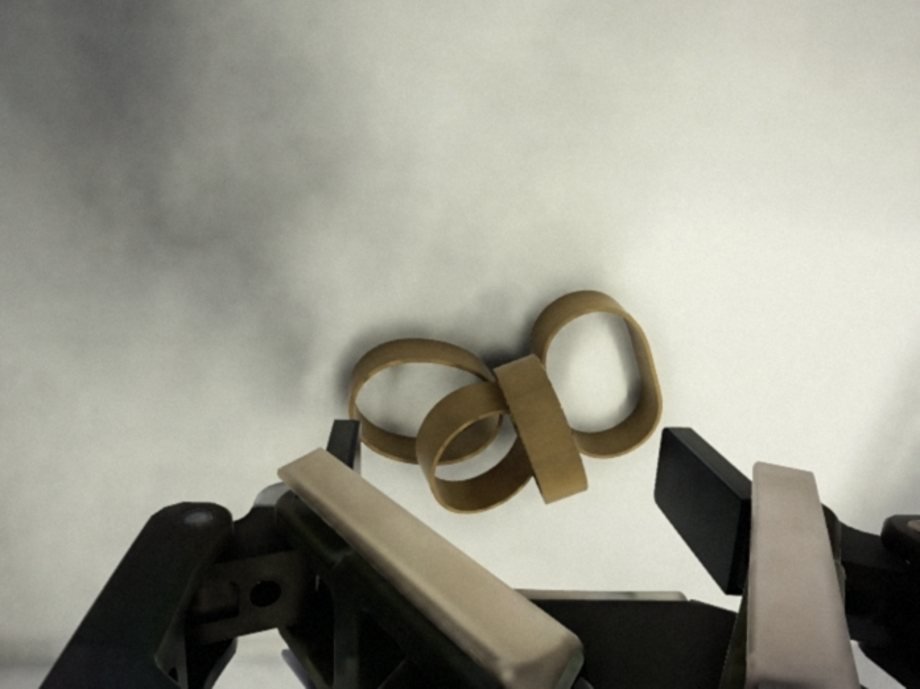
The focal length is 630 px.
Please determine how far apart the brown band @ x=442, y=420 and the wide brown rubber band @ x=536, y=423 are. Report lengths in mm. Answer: Roughly 26 mm.
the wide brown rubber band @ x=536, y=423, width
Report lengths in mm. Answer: Roughly 12 mm.
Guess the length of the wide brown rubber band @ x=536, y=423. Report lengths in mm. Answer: Roughly 39 mm.
